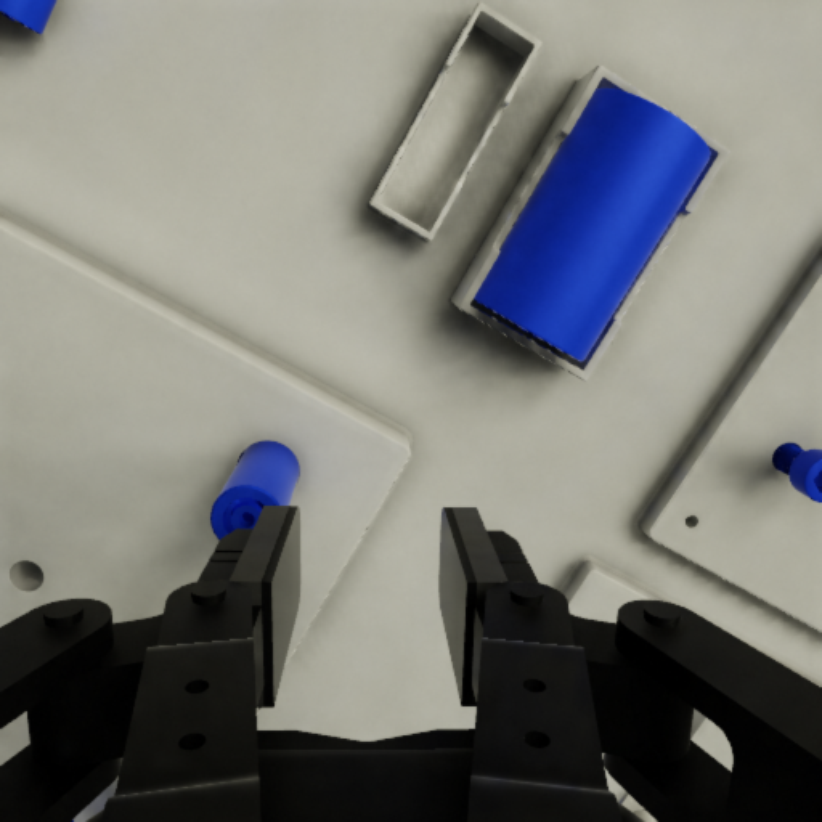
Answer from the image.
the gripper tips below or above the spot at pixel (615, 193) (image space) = below
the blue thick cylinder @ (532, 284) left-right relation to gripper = right
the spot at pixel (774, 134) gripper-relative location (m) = right: 0.11, then up: 0.09, then forward: 0.07
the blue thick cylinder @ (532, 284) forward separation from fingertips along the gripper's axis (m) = 0.04
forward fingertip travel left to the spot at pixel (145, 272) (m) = 0.07
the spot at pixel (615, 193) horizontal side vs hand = right
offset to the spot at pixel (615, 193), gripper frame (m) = right: 0.06, then up: 0.07, then forward: 0.04
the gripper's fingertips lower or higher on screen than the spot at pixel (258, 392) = lower
